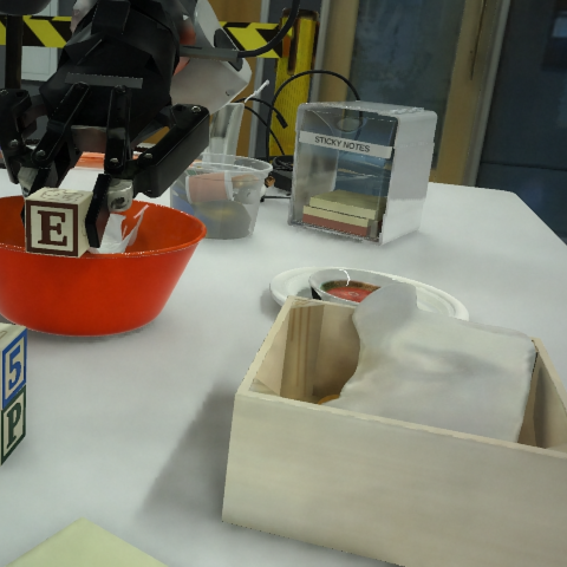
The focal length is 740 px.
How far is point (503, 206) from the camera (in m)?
1.06
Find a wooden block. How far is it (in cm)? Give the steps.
Location: (49, 230)
Edge pixels: (24, 220), (84, 224)
Size in pixels = √((84 − 24)² + (224 − 220)²) = 60 px
Real size ≈ 3.1 cm
Depth = focal length × real size / size in pixels = 740 × 3.1 / 60 = 38.2 cm
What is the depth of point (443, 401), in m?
0.34
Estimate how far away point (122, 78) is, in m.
0.45
